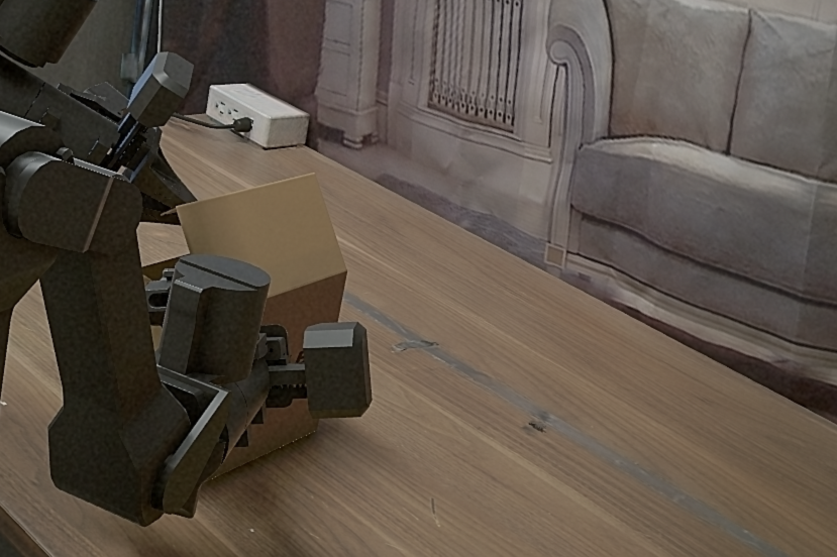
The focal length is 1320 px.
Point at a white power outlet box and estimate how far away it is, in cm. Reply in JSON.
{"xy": [292, 121], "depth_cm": 178.1}
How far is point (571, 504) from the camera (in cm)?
108.3
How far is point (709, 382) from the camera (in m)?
1.340
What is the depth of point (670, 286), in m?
1.414
